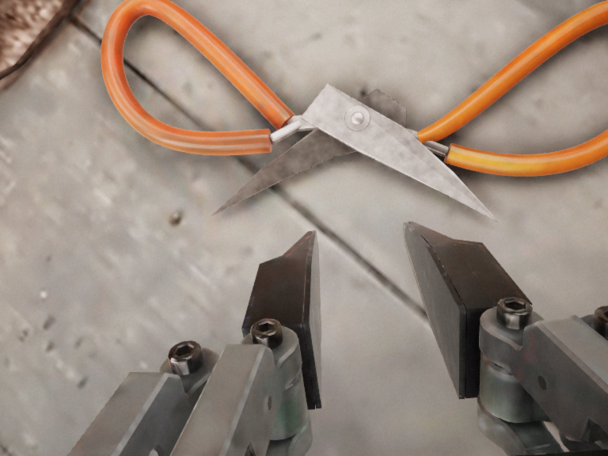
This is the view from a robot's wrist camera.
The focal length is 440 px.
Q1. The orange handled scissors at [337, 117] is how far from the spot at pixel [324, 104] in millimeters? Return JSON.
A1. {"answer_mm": 8}

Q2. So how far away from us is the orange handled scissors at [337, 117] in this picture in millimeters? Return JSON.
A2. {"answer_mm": 188}

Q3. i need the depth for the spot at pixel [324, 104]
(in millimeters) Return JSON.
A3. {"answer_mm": 188}

